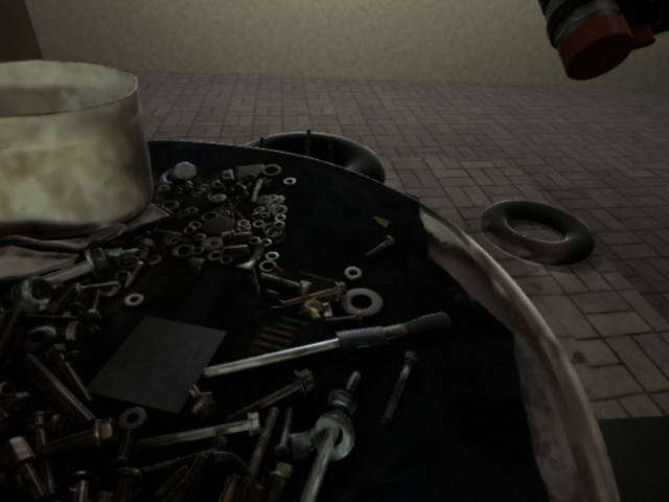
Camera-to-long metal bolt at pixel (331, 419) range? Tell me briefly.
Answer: 209 millimeters, roughly.
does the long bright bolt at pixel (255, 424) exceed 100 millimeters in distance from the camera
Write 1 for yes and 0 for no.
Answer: 1
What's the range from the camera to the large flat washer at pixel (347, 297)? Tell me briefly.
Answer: 301 millimeters, roughly.
